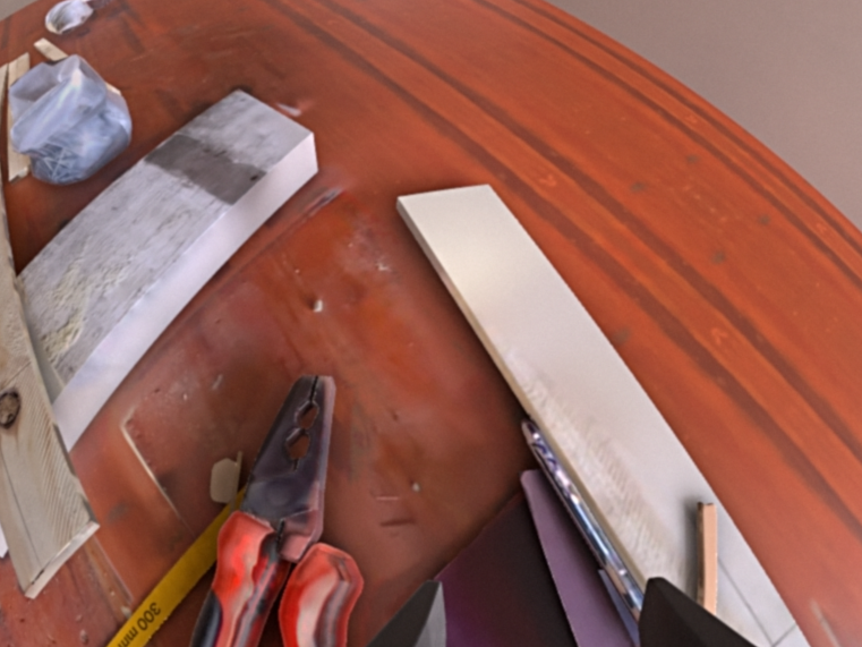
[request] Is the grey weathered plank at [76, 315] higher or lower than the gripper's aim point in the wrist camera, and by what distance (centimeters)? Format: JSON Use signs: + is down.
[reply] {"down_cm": -3.4}
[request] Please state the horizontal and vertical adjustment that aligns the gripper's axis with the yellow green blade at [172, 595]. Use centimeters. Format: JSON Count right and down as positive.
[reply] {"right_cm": -14.7, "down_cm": 7.4}
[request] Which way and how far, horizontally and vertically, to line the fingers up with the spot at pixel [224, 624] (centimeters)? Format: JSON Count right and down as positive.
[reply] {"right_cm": -11.2, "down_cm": 6.9}
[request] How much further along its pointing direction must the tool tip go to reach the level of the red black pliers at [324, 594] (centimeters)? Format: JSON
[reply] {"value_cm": 6.1}
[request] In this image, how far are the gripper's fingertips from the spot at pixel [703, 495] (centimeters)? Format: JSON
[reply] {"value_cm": 15.6}
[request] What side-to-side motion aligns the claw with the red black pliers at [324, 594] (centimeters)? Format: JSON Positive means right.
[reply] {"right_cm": -7.4}
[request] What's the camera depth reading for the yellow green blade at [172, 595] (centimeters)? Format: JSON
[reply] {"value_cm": 17.2}
